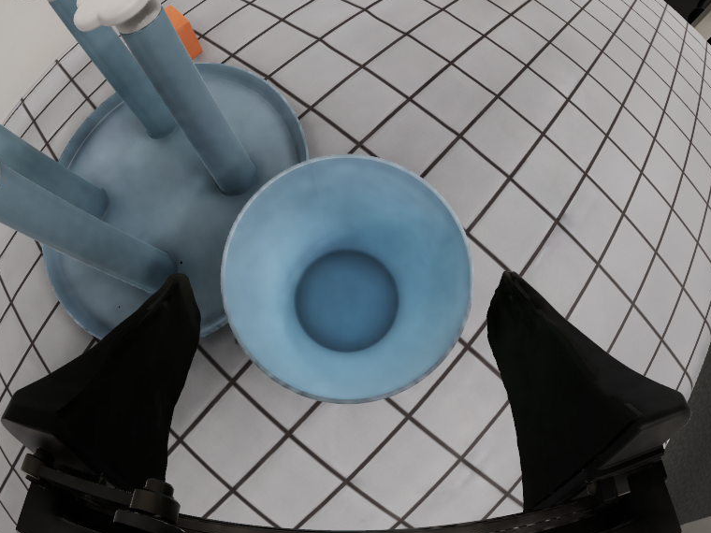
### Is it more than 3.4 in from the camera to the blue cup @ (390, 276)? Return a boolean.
true

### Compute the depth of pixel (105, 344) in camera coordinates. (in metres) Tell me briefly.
In camera coordinates, pixel (105, 344) has a depth of 0.074 m.

